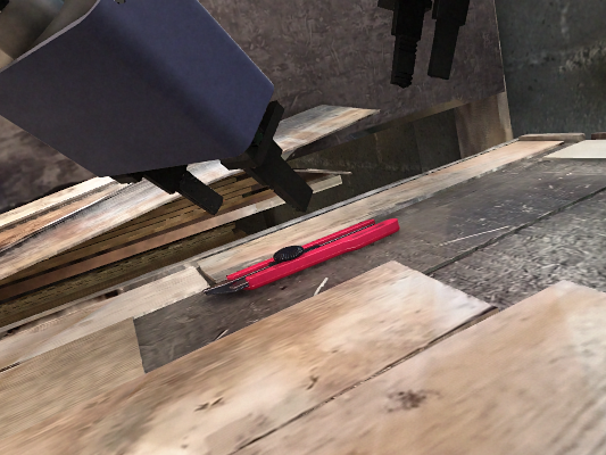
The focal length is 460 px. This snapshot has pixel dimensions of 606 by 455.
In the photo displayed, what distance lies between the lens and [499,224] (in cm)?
32.9

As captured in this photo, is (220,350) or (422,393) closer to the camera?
(422,393)

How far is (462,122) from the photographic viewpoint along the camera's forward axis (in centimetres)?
89.1

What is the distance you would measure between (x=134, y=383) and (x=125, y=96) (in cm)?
14.6

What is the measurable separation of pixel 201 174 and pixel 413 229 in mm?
220

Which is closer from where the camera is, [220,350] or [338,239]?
[220,350]

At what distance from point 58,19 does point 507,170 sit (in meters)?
0.406

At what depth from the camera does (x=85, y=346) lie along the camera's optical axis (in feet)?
1.033

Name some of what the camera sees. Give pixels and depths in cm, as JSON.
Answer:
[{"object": "brown wooden slat", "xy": [77, 206], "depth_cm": 43.9}, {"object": "pale wooden strip", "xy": [589, 147], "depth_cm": 44.5}, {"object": "long light wooden board", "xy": [63, 333], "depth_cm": 34.9}, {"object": "red utility knife", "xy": [328, 248], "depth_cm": 34.6}]

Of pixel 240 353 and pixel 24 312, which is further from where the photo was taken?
pixel 24 312

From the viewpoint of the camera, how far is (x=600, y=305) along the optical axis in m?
0.200

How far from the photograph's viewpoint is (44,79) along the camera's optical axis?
0.698ft

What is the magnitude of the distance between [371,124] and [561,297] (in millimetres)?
506

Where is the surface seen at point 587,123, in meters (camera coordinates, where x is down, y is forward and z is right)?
(-0.158, 0.688, 0.433)

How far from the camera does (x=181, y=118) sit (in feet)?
0.674

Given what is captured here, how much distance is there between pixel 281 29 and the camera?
607 mm

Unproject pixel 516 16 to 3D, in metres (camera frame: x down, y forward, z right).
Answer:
(-0.340, 0.733, 0.345)

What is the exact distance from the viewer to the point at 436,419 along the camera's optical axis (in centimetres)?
16.4
